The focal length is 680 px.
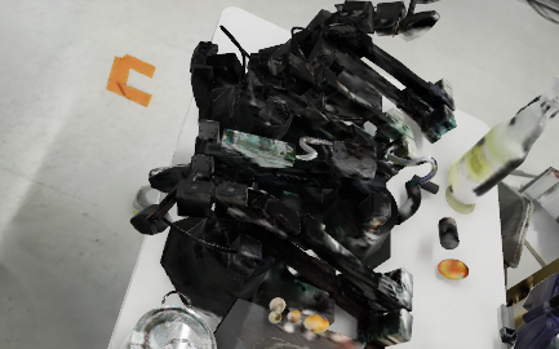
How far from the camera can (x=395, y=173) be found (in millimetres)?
1134

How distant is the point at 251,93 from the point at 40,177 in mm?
800

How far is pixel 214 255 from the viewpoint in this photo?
849 millimetres

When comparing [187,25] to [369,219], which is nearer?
[369,219]

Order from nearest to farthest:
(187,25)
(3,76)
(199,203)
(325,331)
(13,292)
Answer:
1. (199,203)
2. (325,331)
3. (13,292)
4. (3,76)
5. (187,25)

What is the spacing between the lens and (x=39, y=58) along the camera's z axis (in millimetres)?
1806

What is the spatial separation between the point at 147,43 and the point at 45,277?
2.646 ft

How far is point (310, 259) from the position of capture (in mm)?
901

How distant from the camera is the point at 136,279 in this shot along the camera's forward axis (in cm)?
86.8

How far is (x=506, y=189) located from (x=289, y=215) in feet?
4.28

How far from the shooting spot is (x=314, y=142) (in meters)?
0.96

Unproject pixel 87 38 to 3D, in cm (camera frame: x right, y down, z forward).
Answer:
(-54.4, -38.5, 191.5)

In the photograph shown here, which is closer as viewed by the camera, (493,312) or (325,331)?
(325,331)

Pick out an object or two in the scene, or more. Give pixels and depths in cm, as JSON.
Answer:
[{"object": "bottle", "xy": [483, 176], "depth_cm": 115.1}, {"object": "orange toy", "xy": [457, 269], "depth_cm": 107.3}]

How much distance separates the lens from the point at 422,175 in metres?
1.21

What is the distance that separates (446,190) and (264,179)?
1.311 ft

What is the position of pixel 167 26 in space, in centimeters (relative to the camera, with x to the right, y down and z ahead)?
(-34.4, -45.3, 207.7)

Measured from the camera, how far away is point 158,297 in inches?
34.13
